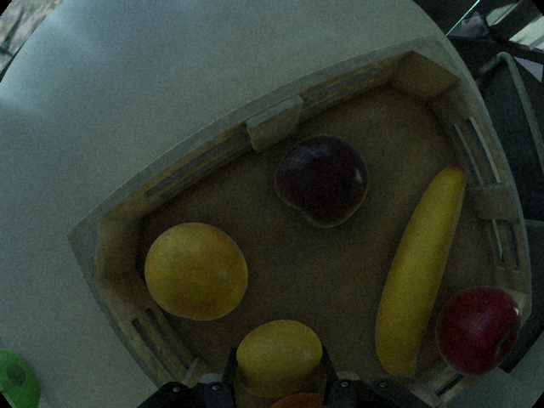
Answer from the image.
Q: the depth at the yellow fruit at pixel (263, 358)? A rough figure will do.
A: 10 cm
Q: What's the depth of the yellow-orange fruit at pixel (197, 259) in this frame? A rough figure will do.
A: 10 cm
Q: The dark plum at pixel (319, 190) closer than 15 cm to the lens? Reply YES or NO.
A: YES
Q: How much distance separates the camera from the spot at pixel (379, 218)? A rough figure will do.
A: 15 cm
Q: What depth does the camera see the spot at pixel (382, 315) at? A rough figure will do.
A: 13 cm
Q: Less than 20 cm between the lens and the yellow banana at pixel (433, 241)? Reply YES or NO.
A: YES
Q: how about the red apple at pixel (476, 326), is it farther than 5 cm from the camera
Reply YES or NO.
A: YES
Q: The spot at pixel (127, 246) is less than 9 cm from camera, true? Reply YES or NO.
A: NO
